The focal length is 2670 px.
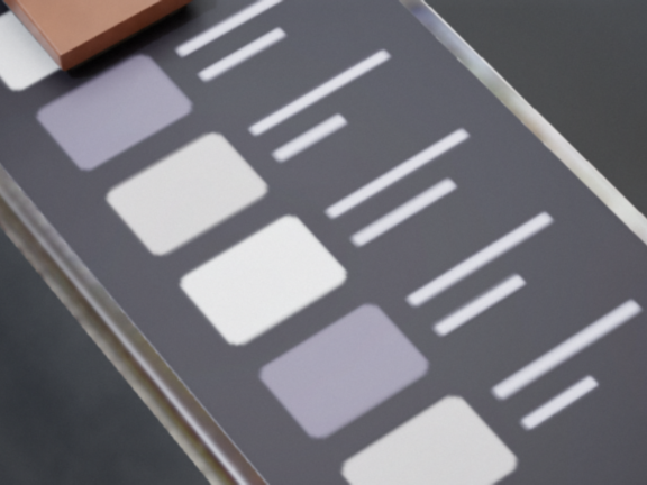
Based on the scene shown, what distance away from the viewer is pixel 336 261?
1.396 ft

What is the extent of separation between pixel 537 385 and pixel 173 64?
89mm

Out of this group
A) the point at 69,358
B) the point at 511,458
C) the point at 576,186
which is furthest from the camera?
the point at 69,358

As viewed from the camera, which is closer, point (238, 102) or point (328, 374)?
point (328, 374)

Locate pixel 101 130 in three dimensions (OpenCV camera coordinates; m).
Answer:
(-0.037, -0.019, 0.445)

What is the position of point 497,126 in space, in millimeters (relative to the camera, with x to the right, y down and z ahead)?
(29, -19, 440)

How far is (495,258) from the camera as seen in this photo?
424 mm

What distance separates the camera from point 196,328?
0.42 metres

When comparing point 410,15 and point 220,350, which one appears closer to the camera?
point 220,350

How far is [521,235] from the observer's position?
1.399 feet

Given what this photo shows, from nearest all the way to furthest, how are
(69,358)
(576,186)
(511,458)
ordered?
(511,458)
(576,186)
(69,358)

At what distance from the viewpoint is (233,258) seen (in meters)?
0.43

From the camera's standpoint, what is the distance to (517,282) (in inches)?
16.57

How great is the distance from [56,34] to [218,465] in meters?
0.09

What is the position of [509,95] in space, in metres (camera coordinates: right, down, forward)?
(0.031, -0.024, 0.445)

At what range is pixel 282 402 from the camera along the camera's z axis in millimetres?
410

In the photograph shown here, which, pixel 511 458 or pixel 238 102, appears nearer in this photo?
pixel 511 458

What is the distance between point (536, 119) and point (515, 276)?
0.107 ft

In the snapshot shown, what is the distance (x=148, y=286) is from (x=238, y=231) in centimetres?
1.7

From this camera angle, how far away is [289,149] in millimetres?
440

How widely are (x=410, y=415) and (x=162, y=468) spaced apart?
197 millimetres

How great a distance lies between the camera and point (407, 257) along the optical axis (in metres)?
0.42

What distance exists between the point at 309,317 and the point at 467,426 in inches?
1.27
